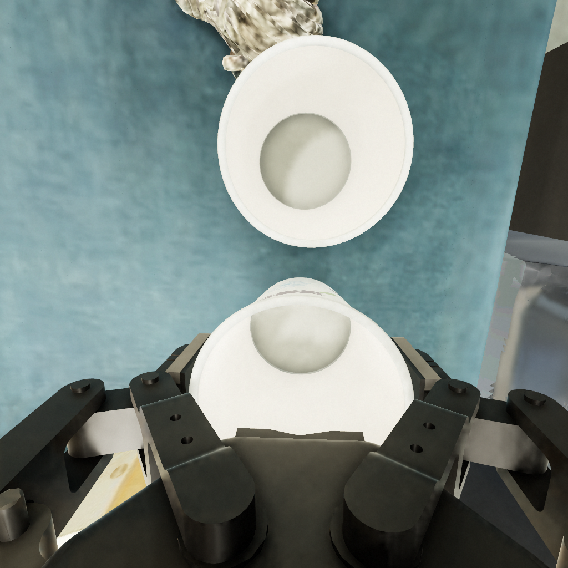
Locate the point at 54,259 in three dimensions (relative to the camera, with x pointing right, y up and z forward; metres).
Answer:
(-0.148, 0.016, 0.227)

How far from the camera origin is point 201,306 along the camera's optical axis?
23.4 centimetres

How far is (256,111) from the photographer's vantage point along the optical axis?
0.522 ft

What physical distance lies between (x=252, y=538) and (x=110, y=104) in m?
0.23

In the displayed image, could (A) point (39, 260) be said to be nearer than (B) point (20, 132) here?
No

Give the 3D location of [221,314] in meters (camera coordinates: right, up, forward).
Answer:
(-0.042, -0.021, 0.236)

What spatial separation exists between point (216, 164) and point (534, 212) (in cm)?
25.6

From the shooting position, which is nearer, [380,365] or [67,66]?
[380,365]

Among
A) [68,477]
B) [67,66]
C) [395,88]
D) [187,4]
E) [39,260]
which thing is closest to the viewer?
[68,477]

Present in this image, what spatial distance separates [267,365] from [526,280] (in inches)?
12.99

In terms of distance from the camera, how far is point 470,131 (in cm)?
20.4

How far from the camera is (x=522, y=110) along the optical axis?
0.659 feet

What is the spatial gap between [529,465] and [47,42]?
286 mm

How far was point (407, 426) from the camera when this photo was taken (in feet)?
0.26

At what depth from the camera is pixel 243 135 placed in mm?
160

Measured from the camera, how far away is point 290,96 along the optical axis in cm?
16.9

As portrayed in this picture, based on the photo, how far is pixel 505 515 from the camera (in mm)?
447
